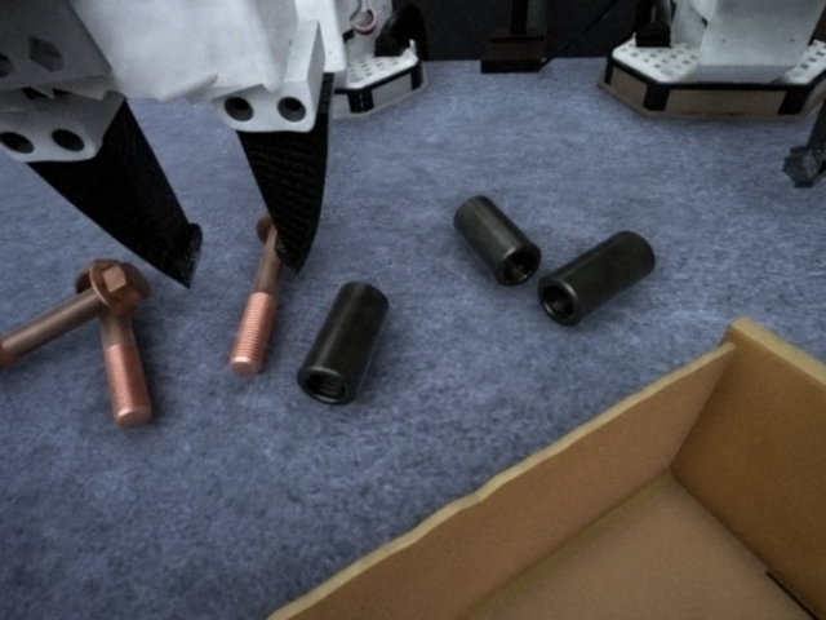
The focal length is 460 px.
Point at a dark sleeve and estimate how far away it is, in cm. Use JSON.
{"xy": [337, 368], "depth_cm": 12.4}
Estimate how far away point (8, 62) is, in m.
0.073
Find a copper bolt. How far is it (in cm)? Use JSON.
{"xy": [267, 279], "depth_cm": 16.3}
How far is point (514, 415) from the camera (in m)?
0.129
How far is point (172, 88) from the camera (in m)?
0.082
